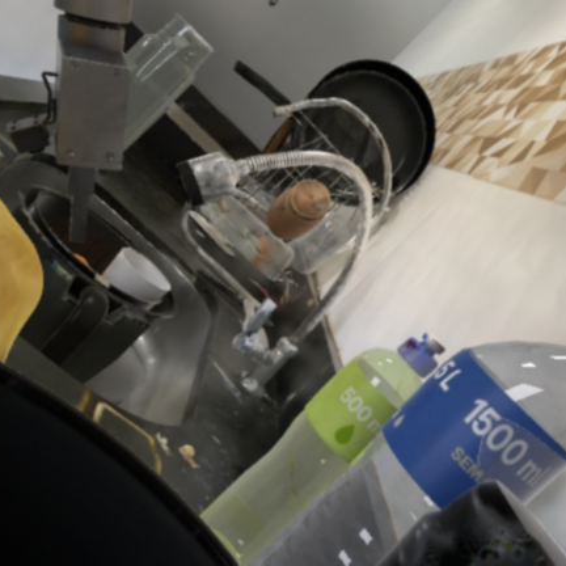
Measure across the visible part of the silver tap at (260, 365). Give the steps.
Real size ≈ 7.8 cm
Edges: (245, 386), (282, 336)
Apparent size = √((282 - 245)² + (386 - 336)²) = 62 px
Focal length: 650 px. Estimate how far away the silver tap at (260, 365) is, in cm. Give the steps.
Distance from the camera = focal length × real size / apparent size = 650 × 7.8 / 62 = 81.8 cm
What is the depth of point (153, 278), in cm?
93.1
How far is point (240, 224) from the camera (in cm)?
115.6
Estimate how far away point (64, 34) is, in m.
0.47
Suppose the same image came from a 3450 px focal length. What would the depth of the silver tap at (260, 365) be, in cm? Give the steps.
Distance from the camera = focal length × real size / apparent size = 3450 × 7.8 / 62 = 434.0 cm
